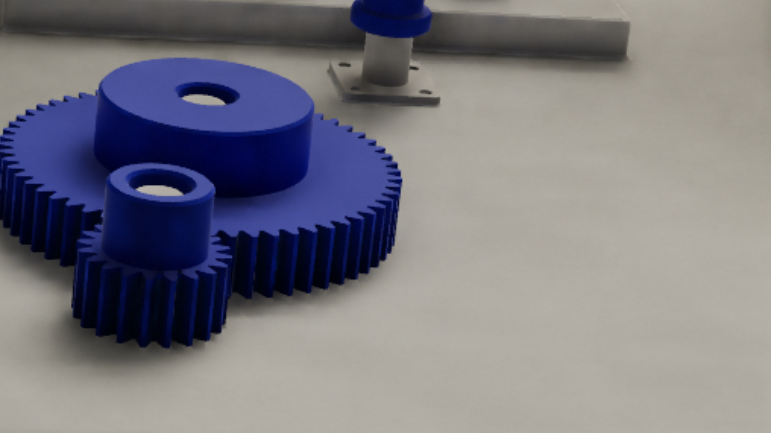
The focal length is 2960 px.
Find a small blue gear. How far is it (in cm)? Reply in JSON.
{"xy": [158, 298], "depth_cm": 41.4}
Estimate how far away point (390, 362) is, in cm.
41.8
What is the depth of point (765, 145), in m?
0.517
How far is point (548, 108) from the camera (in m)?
0.524
